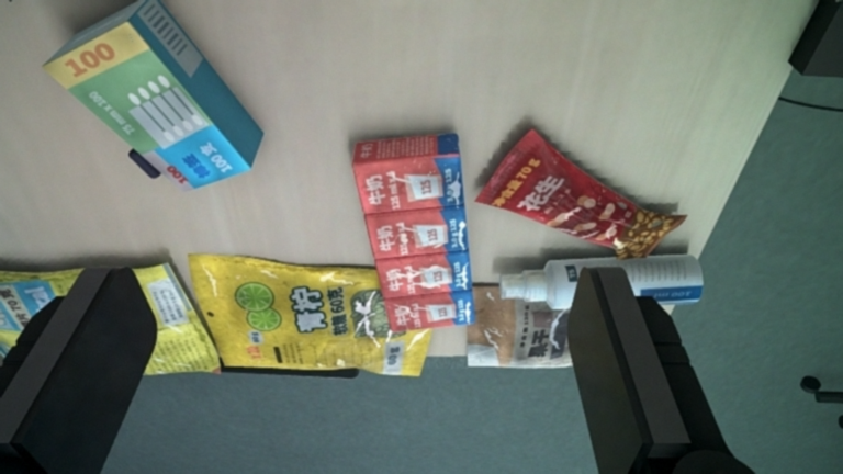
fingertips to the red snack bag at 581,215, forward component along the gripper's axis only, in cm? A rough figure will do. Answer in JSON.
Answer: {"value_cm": 27}
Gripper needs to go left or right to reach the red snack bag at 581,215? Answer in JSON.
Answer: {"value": "right"}
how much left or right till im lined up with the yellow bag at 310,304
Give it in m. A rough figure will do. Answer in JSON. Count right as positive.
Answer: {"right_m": -0.10}
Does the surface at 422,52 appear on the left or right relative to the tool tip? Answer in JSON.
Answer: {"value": "right"}
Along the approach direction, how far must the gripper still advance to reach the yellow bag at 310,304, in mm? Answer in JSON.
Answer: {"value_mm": 288}
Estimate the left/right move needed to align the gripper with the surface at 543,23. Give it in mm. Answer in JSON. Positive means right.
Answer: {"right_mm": 94}
